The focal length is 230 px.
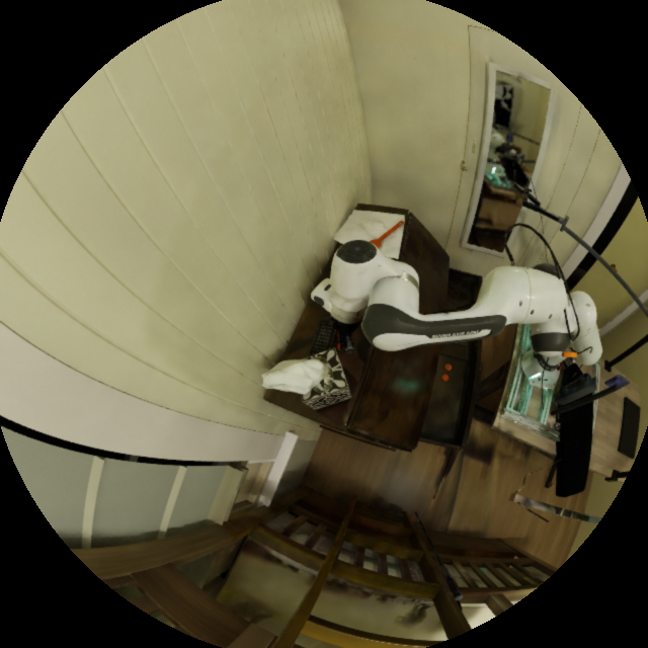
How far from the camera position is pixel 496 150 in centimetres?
74.2

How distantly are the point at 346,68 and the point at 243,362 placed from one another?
1.330 m

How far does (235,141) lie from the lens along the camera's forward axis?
1.168 ft

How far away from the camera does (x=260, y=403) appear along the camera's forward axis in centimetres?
71.4

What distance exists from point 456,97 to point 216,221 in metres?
1.264

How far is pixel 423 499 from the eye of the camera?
117.6cm

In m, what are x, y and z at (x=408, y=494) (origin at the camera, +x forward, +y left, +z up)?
(1.222, -0.574, -1.158)

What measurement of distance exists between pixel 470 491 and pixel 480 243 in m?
1.754

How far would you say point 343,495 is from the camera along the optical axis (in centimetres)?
130.6

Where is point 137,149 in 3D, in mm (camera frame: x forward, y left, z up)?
(193, 273, 255)

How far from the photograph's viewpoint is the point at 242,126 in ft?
1.154

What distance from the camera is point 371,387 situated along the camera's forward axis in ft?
2.141

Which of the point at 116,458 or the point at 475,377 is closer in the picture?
the point at 116,458

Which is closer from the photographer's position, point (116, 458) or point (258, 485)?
point (116, 458)

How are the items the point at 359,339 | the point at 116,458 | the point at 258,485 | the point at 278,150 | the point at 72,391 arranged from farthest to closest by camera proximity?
1. the point at 258,485
2. the point at 359,339
3. the point at 278,150
4. the point at 116,458
5. the point at 72,391

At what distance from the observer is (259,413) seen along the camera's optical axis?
72.2 centimetres

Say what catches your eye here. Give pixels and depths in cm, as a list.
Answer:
- patterned tissue box (306, 375): 51.8 cm
- white paper (357, 233): 95.5 cm

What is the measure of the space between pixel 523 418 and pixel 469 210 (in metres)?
1.248
